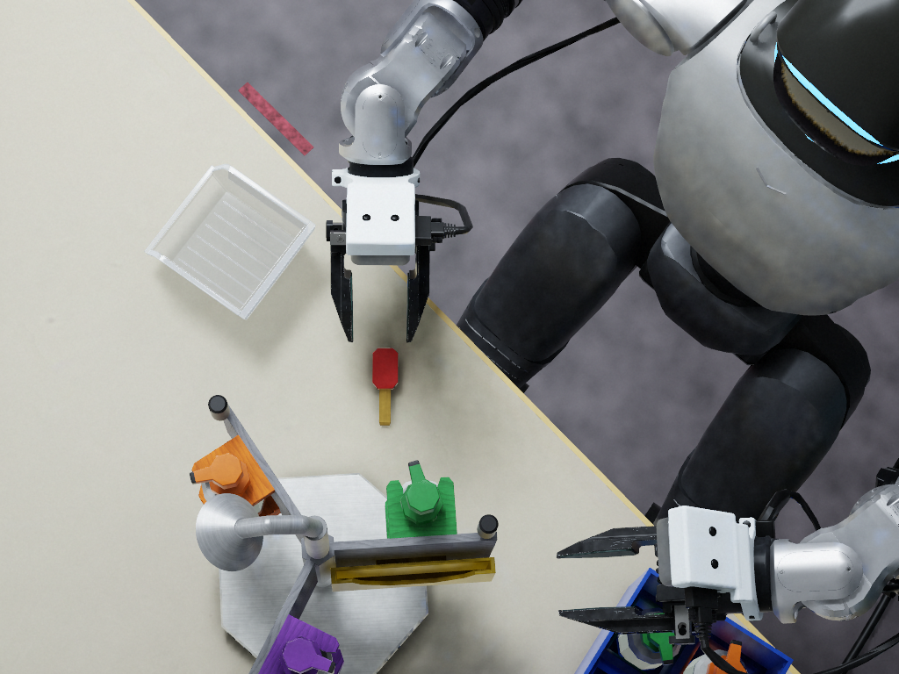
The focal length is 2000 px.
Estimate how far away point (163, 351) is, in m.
1.57
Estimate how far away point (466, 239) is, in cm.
242.0
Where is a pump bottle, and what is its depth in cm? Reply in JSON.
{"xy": [233, 474], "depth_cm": 132.3}
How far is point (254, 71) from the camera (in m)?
2.46
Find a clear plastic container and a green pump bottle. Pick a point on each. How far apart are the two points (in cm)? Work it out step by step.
Clear plastic container: at (248, 256), depth: about 158.7 cm
Green pump bottle: at (424, 508), depth: about 132.3 cm
Difference across the image: about 22.8 cm
Depth difference = 158.7 - 132.3 = 26.4 cm
Straight-line distance = sqrt(difference across the image^2 + depth difference^2) = sqrt(22.8^2 + 26.4^2) = 34.9 cm
